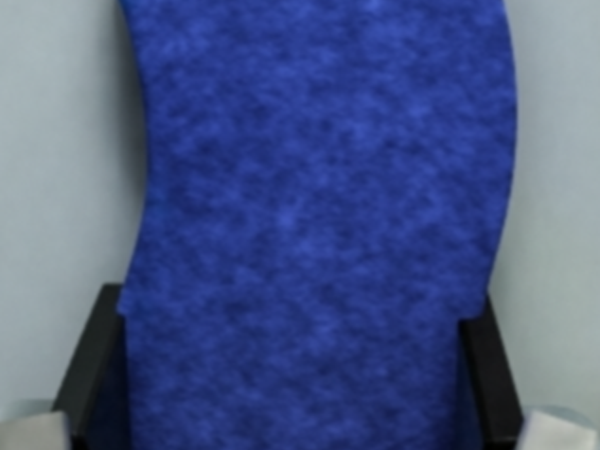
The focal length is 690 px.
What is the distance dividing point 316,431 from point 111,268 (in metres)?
0.052

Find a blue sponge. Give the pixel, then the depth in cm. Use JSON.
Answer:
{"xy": [276, 293], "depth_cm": 11.1}

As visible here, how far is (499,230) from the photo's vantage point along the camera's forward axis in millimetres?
110

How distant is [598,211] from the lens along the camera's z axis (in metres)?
0.127

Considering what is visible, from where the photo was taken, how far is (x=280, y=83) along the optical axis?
0.110 meters

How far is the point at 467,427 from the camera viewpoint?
0.099 metres

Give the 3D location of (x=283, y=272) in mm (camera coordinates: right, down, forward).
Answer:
(-3, 8, 111)

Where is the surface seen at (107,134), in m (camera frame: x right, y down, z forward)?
(-0.038, -0.018, 0.131)

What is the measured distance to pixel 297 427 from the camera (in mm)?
111

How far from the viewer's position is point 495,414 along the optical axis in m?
0.091

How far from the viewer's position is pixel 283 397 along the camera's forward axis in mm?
111

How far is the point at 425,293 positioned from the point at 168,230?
43 mm

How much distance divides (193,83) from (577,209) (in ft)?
0.251

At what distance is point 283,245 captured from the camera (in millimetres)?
111

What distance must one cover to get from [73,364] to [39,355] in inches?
1.43
